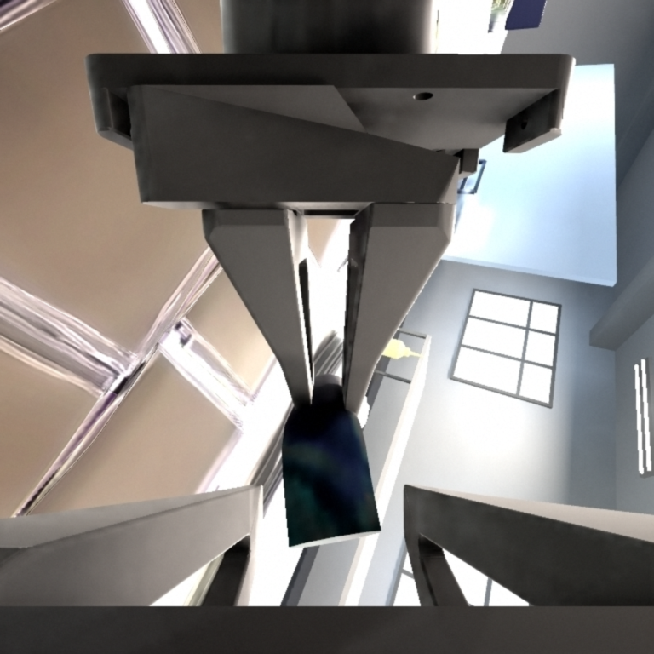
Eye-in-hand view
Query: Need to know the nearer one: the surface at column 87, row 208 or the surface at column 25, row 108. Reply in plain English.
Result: The surface at column 25, row 108 is nearer the lens.
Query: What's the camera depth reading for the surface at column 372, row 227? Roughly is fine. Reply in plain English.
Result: Approximately 0.07m.
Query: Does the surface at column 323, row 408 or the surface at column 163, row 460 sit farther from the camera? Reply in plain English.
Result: Farther: the surface at column 163, row 460
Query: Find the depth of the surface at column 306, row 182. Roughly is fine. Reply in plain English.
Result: Close to 0.07m.
